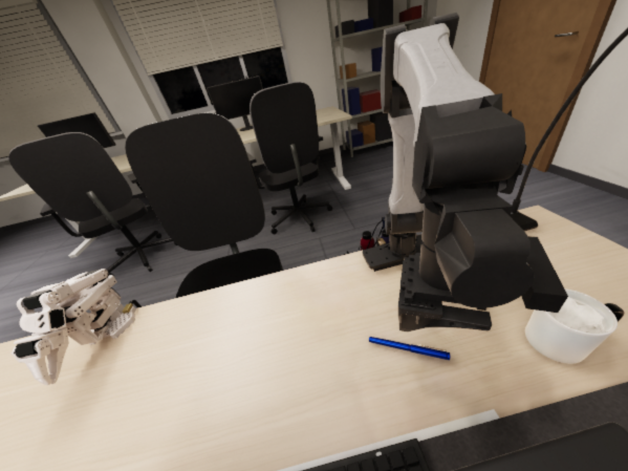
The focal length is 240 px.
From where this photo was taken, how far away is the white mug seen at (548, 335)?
About 0.364 metres
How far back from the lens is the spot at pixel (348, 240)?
About 1.943 metres
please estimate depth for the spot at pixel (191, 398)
About 0.445 metres
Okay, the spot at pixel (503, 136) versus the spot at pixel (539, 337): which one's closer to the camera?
The spot at pixel (503, 136)
